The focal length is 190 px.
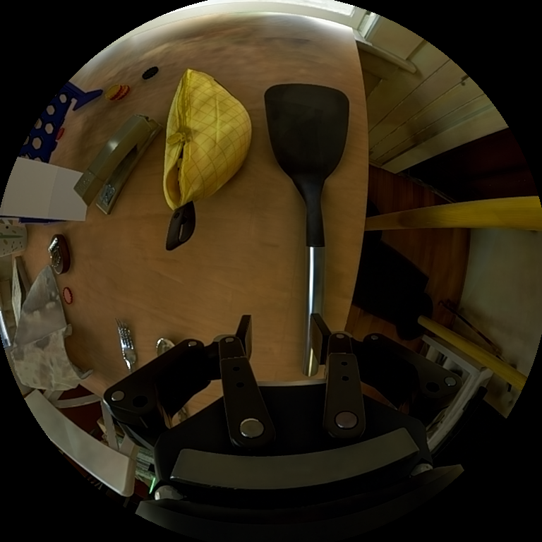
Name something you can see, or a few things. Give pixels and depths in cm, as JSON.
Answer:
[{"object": "reddish-brown oval thumb piano", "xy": [59, 241], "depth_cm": 17.3}, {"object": "stapler", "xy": [107, 164], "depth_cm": 13.9}, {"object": "silver fork", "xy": [130, 356], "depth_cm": 21.7}, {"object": "black spatula", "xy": [322, 112], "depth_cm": 14.8}, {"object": "yellow pouch", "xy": [190, 160], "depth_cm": 12.1}, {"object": "white chair", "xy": [106, 411], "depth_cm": 26.9}]

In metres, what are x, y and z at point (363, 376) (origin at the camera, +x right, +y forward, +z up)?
(0.050, 0.085, -0.057)

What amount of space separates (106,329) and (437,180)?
1558mm

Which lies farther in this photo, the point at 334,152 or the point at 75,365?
the point at 75,365

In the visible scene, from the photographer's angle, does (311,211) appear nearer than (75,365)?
Yes

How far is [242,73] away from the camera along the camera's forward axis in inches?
6.51

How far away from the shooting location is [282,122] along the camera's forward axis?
0.513ft

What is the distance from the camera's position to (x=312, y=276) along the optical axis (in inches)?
7.07

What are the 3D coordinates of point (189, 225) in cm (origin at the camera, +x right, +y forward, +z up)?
(-6.0, 13.0, 3.4)

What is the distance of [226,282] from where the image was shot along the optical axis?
208 mm

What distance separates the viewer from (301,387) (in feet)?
0.20

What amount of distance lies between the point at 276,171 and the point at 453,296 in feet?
5.61

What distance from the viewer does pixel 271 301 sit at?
0.21m

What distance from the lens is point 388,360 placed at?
79 millimetres

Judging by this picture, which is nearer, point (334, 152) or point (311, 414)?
point (311, 414)

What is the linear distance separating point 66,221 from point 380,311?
1.34 metres

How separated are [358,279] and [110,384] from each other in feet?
3.58

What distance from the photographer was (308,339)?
19.7cm
